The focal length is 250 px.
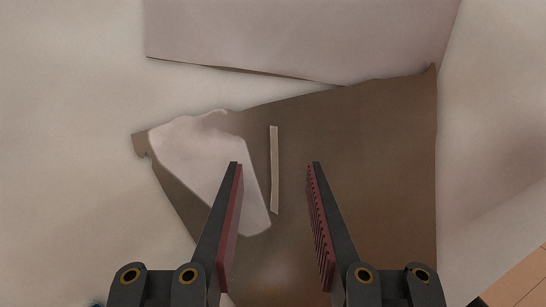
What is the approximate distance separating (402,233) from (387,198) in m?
0.04

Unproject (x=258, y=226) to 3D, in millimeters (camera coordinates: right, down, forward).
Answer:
(-12, 63, 219)

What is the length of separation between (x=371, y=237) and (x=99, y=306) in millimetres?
265

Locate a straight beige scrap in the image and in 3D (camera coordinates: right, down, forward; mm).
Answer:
(275, 205), at (2, 44, 212)

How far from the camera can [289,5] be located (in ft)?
0.58

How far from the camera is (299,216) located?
21.7cm

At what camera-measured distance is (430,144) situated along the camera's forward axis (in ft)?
0.66

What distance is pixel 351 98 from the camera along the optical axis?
7.48 inches

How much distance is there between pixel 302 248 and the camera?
0.739 ft

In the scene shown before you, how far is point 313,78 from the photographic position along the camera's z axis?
189mm

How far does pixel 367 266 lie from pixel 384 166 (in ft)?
0.44

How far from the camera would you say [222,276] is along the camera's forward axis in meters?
0.10

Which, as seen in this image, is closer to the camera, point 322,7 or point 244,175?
point 322,7

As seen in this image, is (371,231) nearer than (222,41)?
No

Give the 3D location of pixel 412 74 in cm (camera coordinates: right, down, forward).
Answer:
(10.4, -5.9, 18.9)

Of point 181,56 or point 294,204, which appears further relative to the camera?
point 294,204

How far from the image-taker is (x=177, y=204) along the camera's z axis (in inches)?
8.44

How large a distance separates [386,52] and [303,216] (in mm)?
143
